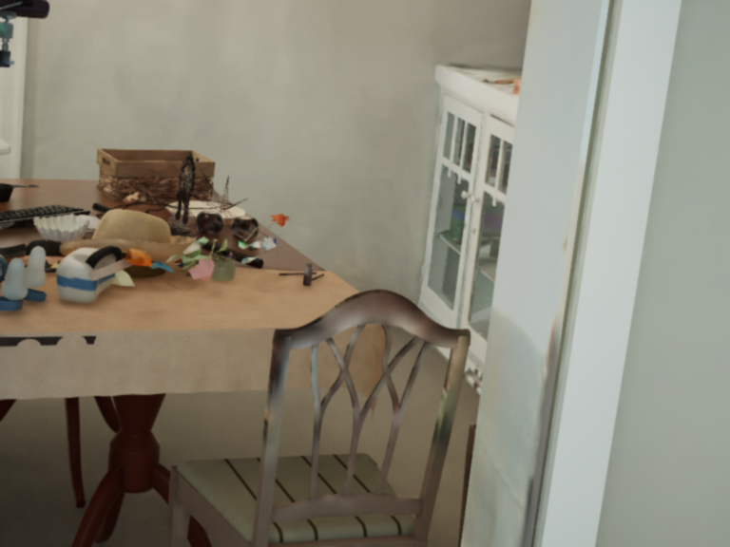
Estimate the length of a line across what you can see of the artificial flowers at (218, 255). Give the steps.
True size ≈ 10.4 cm
Endpoints: (205, 281), (227, 241)
Size in the image = √((227 − 205)² + (281 − 241)²) = 46 px
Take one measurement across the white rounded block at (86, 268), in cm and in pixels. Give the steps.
True size ≈ 10.8 cm
Endpoints: (71, 253), (105, 288)
Size in the image = √((105 − 71)² + (288 − 253)²) = 49 px
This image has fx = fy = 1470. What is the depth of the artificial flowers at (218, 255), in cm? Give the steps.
Depth = focal length × true size / size in the image = 1470 × 10.4 / 46 = 332.3 cm
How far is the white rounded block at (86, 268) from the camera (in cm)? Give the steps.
Depth = focal length × true size / size in the image = 1470 × 10.8 / 49 = 324.0 cm
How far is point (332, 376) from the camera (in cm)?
322.7
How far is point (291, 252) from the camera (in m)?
3.86
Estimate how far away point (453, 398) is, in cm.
291.2
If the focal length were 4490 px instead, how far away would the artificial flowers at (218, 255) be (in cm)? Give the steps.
Depth = focal length × true size / size in the image = 4490 × 10.4 / 46 = 1015.1 cm
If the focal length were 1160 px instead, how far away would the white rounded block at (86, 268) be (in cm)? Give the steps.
Depth = focal length × true size / size in the image = 1160 × 10.8 / 49 = 255.7 cm
